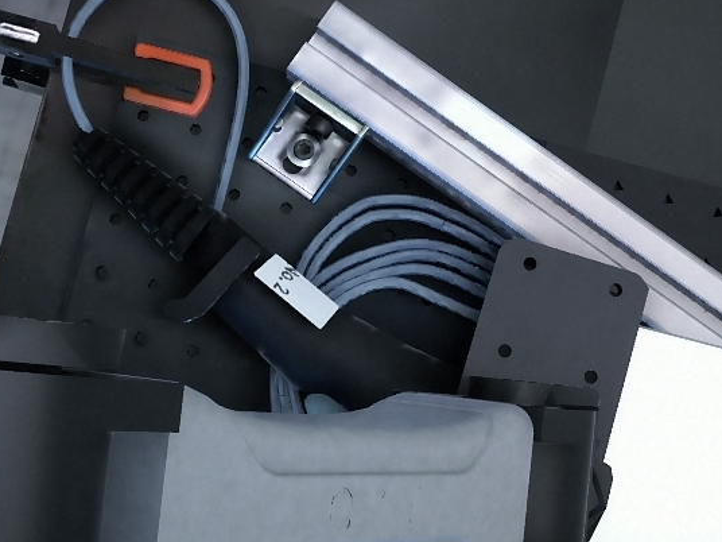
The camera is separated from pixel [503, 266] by 70.1 centimetres.
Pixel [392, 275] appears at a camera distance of 73.9 centimetres.
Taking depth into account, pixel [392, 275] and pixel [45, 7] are 87.6 centimetres apart.
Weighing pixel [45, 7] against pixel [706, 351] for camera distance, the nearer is pixel [706, 351].
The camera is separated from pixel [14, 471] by 34.7 centimetres.
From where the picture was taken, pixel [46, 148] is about 76.4 centimetres away.
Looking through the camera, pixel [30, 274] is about 76.1 centimetres away.
